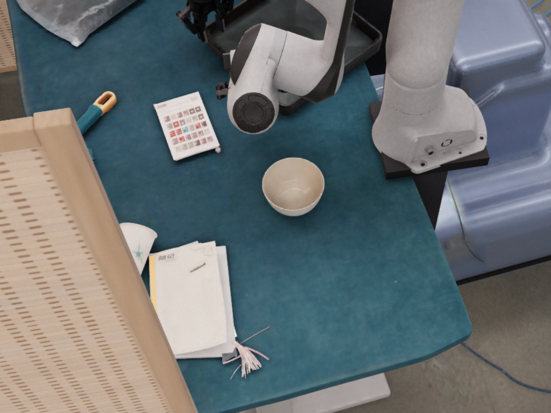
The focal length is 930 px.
<question>Distance of the white box @ (182, 126) from the lens? A rough figure will do. Answer in a sentence.</question>
<answer>The depth is 188 centimetres.</answer>
<question>For this image, determine the depth of the white book @ (180, 301). A rough figure will do. Answer in a sentence.</question>
<answer>The camera is 169 centimetres from the white book @ (180, 301).</answer>
<question>Which of these two is further from the camera: the spot at pixel (153, 4), the spot at pixel (394, 8)? Answer in a sentence.</question>
<answer>That's the spot at pixel (153, 4).</answer>
<question>How much is the distance from the white box @ (182, 126) to the white book @ (180, 301)? A rough figure will do. Tell me briefly.</question>
<answer>Straight line: 39 centimetres.</answer>
<question>Between the cream bowl @ (298, 179) and the spot at pixel (5, 125), what's closest to the camera? Answer in a sentence.</question>
<answer>The spot at pixel (5, 125) is nearer the lens.</answer>
<question>Work out how far the spot at pixel (360, 33) is from the camera's viewpoint. A rough figure will do. Tell me briefly.</question>
<answer>200 centimetres from the camera.</answer>
<question>For this image, determine the depth of the spot at pixel (438, 132). A rough figure will do. Tell me briefly.</question>
<answer>About 175 centimetres from the camera.</answer>
<question>Depth to the spot at pixel (224, 134), please. A rough figure will do. Answer in a sentence.</question>
<answer>Its depth is about 189 centimetres.</answer>
